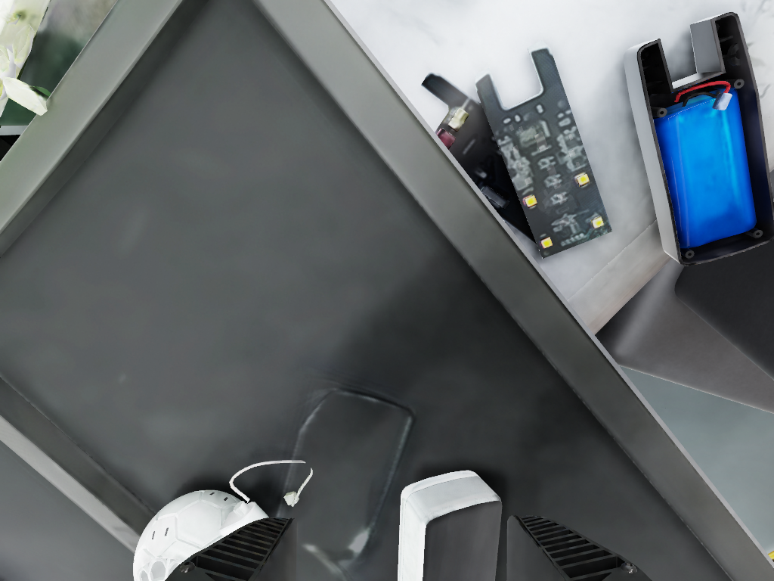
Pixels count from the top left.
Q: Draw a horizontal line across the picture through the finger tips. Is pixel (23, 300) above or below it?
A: Above.
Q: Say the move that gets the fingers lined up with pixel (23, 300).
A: Left: 19.7 cm / up: 9.1 cm.
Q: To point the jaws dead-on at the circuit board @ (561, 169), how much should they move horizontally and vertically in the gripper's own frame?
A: Right: 8.7 cm / up: 16.0 cm.
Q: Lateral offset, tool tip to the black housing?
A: Right: 13.3 cm.
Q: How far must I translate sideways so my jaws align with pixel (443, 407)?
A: Right: 2.2 cm.
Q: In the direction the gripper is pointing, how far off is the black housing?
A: 3.0 cm.
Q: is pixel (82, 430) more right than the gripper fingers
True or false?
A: False.
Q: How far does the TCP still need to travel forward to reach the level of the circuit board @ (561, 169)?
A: 5.9 cm.
